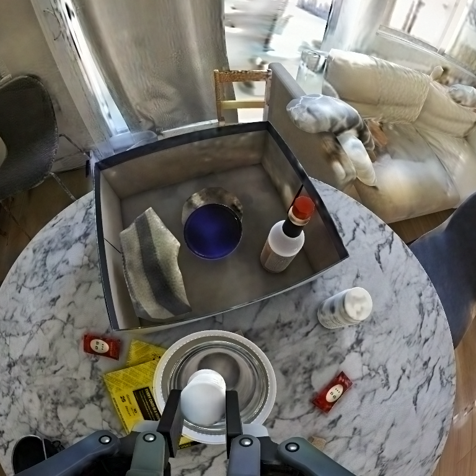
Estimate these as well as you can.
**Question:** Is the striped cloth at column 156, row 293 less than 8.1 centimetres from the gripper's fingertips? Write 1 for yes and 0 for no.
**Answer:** 0

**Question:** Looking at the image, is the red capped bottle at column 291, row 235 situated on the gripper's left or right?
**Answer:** right

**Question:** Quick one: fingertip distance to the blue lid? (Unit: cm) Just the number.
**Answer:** 27

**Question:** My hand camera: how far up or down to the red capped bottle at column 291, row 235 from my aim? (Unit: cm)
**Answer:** up 9

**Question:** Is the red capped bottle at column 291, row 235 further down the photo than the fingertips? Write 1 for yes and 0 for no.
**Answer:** 0

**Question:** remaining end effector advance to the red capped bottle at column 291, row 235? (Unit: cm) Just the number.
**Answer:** 17

